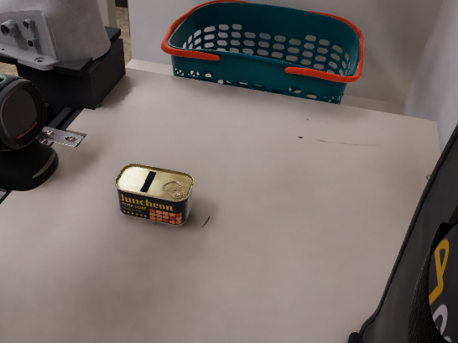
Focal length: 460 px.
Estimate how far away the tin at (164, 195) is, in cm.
60.3
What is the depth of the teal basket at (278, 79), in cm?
90.2
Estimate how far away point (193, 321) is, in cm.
51.3
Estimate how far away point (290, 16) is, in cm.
99.7
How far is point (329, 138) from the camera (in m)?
0.769
